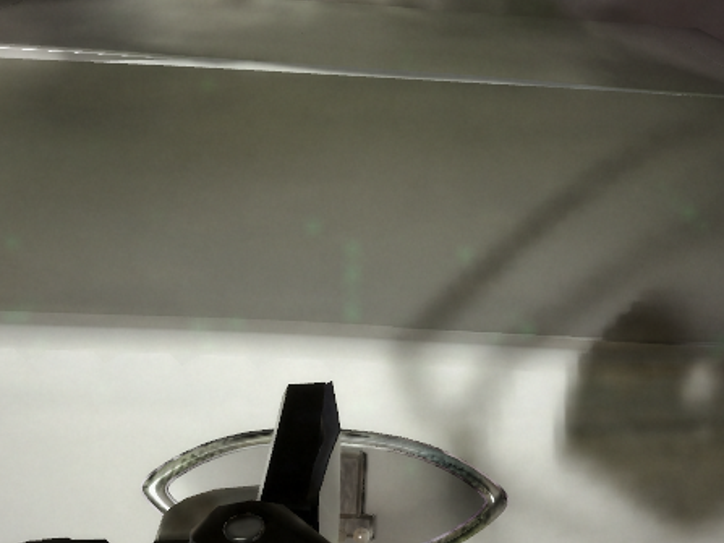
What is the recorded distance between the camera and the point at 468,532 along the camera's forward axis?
0.28 meters

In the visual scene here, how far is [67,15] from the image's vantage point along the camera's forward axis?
0.85m

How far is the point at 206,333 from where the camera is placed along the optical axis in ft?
0.98

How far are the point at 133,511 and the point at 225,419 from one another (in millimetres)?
33

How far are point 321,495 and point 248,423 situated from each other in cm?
16.1

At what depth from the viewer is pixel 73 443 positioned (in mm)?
284

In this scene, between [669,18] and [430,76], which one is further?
[669,18]

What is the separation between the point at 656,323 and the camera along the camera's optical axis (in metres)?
0.32

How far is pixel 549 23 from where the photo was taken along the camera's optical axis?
1.01 meters

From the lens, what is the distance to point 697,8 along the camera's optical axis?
1.06 metres

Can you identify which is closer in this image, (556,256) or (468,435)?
(468,435)

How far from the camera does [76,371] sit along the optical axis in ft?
0.95

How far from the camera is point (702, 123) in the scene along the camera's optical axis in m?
0.60

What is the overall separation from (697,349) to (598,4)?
2.722ft

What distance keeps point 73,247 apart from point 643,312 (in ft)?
0.63

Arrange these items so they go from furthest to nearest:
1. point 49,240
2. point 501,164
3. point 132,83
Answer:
point 132,83, point 501,164, point 49,240

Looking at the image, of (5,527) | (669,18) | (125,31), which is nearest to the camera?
(5,527)

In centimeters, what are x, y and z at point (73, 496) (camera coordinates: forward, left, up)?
(28.2, 7.5, -5.9)

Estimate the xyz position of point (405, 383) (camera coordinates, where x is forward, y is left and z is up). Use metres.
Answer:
(0.289, -0.012, -0.030)

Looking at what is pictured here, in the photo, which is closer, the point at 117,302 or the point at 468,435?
the point at 468,435

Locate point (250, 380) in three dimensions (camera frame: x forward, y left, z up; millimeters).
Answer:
(289, 30, -29)

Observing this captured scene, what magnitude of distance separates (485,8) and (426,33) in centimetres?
19.7

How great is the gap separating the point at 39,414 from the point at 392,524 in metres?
0.10
